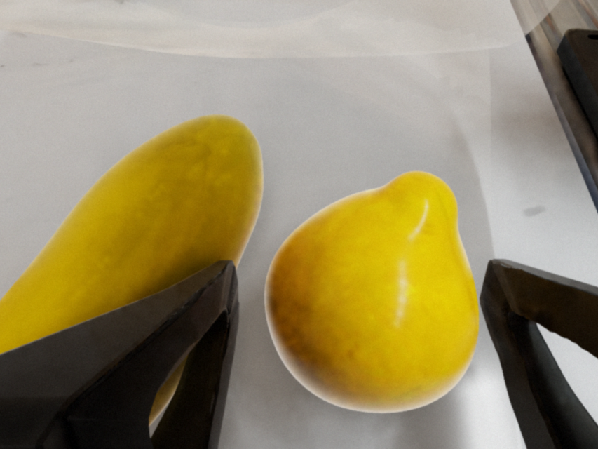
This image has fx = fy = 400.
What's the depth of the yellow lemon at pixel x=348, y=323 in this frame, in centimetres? About 7.8 cm.
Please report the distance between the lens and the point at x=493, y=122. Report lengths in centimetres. About 19.4 cm.
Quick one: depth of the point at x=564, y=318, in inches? About 3.0 in.
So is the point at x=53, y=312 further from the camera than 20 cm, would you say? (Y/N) N.
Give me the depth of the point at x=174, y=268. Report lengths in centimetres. About 10.3 cm.
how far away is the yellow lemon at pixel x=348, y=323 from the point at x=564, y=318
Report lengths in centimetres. About 4.2 cm.
